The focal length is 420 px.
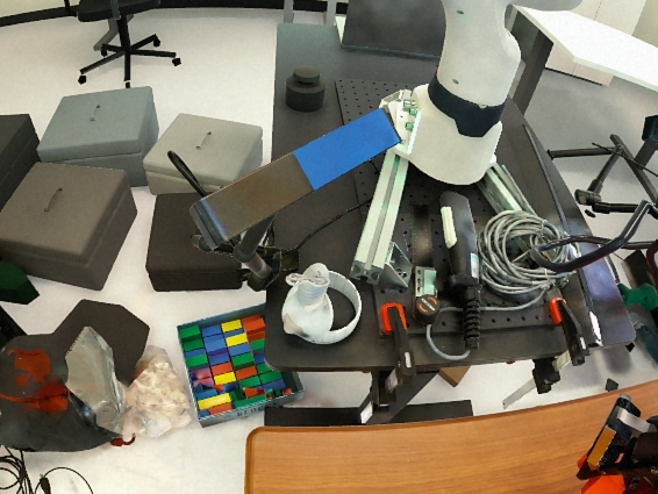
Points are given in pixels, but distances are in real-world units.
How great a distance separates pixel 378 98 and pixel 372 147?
0.591 meters

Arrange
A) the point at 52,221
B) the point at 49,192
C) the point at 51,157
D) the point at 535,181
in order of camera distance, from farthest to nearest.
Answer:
the point at 51,157
the point at 49,192
the point at 52,221
the point at 535,181

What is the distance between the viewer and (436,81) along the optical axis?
55.5 cm

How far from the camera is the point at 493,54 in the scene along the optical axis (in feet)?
1.528

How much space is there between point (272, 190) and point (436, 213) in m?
0.431

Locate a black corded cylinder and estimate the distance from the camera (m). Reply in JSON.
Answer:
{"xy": [465, 285], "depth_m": 0.529}

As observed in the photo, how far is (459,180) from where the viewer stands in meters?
0.626

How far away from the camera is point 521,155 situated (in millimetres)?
790

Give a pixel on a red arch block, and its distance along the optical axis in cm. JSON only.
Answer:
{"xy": [610, 486], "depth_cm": 24.8}

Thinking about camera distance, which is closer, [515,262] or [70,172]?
[515,262]

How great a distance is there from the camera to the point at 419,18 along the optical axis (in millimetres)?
903

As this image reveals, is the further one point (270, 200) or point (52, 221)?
point (52, 221)

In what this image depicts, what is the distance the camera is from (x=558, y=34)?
1400 mm

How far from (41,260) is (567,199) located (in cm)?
147.4

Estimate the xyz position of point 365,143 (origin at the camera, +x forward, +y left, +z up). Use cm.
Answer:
(29.9, -2.8, 7.6)

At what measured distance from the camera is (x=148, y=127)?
5.069ft

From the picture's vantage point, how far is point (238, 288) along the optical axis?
1.323m

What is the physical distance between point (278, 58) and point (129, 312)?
2.876 feet

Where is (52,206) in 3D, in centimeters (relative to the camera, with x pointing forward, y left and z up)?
(115.7, 90.9, 13.0)
